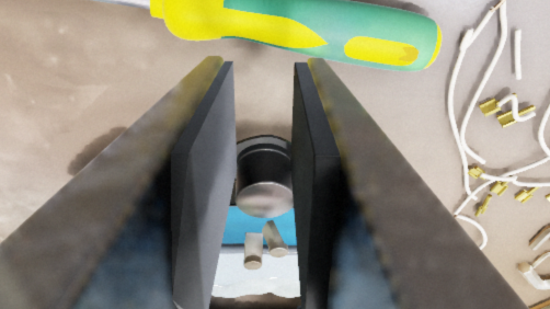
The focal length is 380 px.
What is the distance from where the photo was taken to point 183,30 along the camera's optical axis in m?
0.140

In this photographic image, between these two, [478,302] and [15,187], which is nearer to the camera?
[478,302]

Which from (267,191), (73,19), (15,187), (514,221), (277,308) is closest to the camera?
(267,191)

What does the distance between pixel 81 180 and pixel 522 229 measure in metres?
0.298

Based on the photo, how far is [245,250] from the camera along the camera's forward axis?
104mm

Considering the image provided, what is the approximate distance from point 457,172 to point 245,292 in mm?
141

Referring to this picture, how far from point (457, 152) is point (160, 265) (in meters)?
0.206

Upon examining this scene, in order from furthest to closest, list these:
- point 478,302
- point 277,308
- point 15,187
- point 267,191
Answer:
1. point 277,308
2. point 15,187
3. point 267,191
4. point 478,302

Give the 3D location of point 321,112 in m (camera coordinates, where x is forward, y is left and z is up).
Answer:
(0.056, -0.007, 0.006)

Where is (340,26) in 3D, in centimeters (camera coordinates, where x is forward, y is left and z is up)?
(14.0, -2.4, 4.8)

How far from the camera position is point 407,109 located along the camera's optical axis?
0.191 m

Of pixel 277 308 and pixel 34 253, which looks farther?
pixel 277 308

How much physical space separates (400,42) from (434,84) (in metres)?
0.050

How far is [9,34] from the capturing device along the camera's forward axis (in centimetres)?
16.4

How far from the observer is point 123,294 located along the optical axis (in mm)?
31

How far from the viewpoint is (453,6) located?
6.16 inches

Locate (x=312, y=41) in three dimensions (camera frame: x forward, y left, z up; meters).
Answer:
(0.143, -0.014, 0.043)

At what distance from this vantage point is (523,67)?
0.176m

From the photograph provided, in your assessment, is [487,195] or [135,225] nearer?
[135,225]

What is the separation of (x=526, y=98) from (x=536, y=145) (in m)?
0.037

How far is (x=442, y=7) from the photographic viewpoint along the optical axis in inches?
6.17

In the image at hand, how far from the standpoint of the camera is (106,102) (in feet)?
0.614

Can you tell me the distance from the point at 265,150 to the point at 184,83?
37 mm
